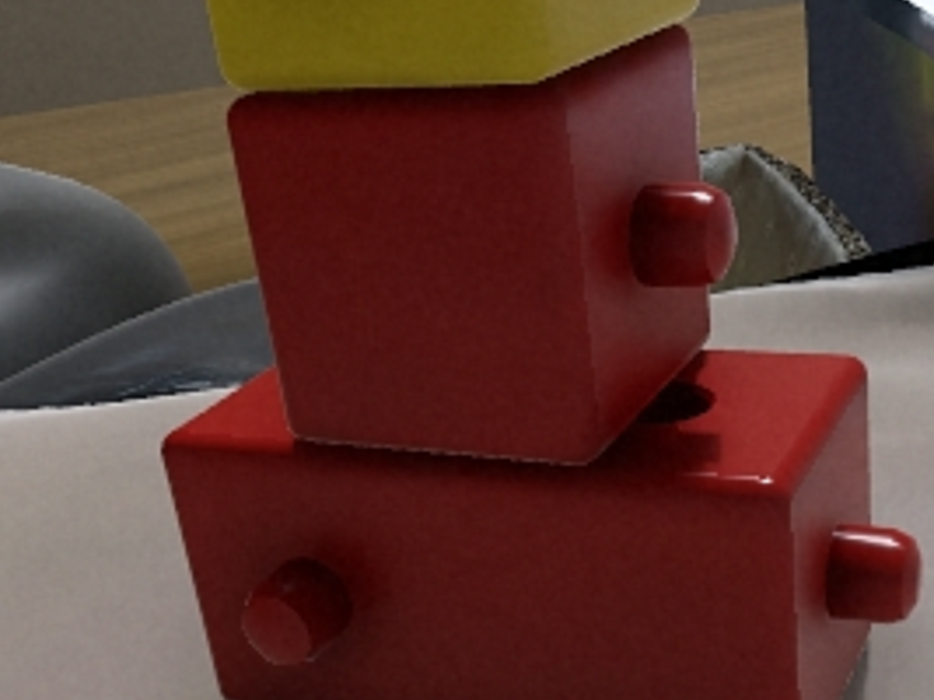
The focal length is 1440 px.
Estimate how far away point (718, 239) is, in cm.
13.3
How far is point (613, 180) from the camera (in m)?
0.131
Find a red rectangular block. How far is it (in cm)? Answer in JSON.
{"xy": [634, 600], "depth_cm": 13.7}
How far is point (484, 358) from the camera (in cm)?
13.2
